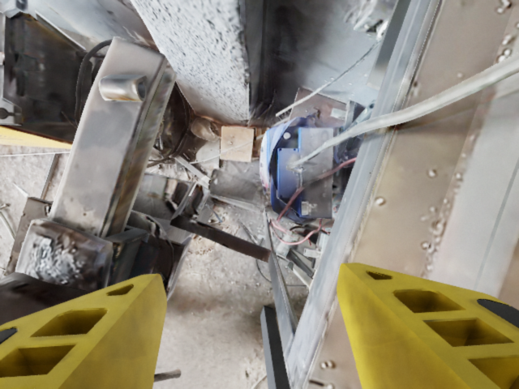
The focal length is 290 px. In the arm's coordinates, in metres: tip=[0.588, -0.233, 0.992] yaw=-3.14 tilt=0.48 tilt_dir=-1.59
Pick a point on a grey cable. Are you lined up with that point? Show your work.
Grey cable: at (478, 82)
Going straight down, the gripper lands at: (246, 193)
Gap right in the picture ≈ 0.089 m
Gap up in the picture ≈ 0.066 m
Picture right, in the arm's axes = (cos(yaw), sin(yaw)) = (cos(-3.14), sin(-3.14)) = (-1.000, -0.002)
Picture up, in the arm's axes = (-sin(yaw), cos(yaw)) = (0.002, -1.000)
Move = gap right × picture right + gap up × picture up = 0.089 × (-1.000, -0.002) + 0.066 × (0.002, -1.000) = (-0.089, -0.066) m
Goal = tip + move = (0.588, -0.233) + (-0.089, -0.066) = (0.499, -0.299) m
Distance to move = √((-0.089)² + (-0.066)²) = 0.111 m
Lined up (within 0.02 m)? 0.111 ≥ 0.02, so no
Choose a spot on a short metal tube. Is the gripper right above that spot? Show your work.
Short metal tube: at (122, 91)
Going straight down, the gripper lands at: (246, 193)
Gap right in the picture ≈ -0.103 m
Gap up in the picture ≈ 0.116 m
Picture right, in the arm's axes = (cos(yaw), sin(yaw)) = (cos(-3.14), sin(-3.14)) = (-1.000, -0.002)
Picture up, in the arm's axes = (-sin(yaw), cos(yaw)) = (0.002, -1.000)
Move = gap right × picture right + gap up × picture up = -0.103 × (-1.000, -0.002) + 0.116 × (0.002, -1.000) = (0.103, -0.116) m
Goal = tip + move = (0.588, -0.233) + (0.103, -0.116) = (0.691, -0.349) m
Distance to move = √(0.103² + (-0.116)²) = 0.155 m
Lined up (within 0.02 m)? 0.155 ≥ 0.02, so no
